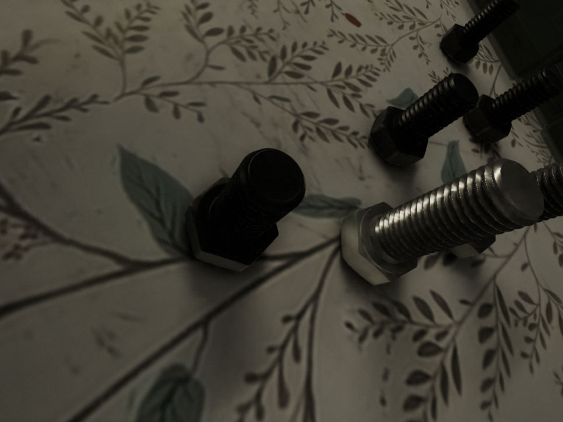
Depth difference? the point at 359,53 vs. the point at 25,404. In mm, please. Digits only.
93

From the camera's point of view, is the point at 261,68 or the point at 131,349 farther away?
point at 261,68

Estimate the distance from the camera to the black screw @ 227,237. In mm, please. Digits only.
77

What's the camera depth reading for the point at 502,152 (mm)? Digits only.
176

